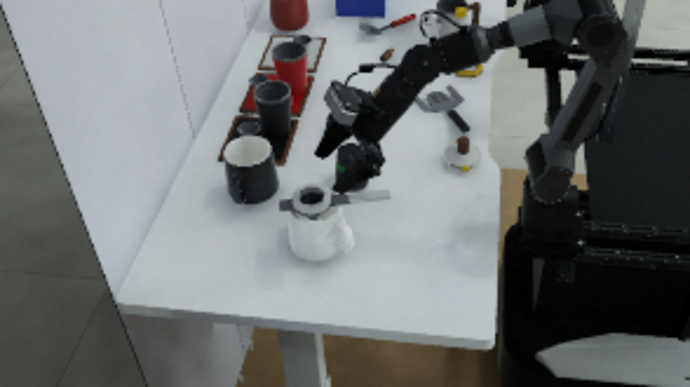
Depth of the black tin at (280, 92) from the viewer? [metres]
1.50

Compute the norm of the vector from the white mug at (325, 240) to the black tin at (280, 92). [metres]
0.39

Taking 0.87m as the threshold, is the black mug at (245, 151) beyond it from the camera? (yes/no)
Yes.

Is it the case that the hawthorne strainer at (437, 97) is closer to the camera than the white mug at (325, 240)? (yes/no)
No.

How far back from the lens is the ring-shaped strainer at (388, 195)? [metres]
1.24

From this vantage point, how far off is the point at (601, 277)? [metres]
1.67

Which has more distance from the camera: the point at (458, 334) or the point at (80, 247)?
point at (80, 247)

